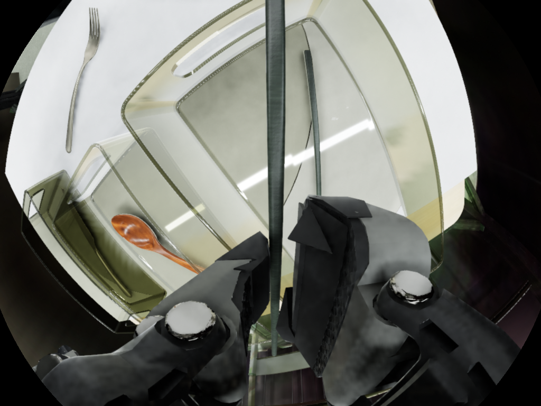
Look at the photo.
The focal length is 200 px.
Moving straight along its axis, the tool tip reaches the level of the brown wooden spoon located at (121, 223) after 4 inches.
In tool coordinates, the vertical delta from the gripper's pointing axis to the silver fork located at (73, 103) is 5 inches up.
The sideways correction needed to align the end effector with the silver fork located at (73, 103) is 9 inches to the left.
To bring the tool in line with the brown wooden spoon located at (121, 223), nudge it left.
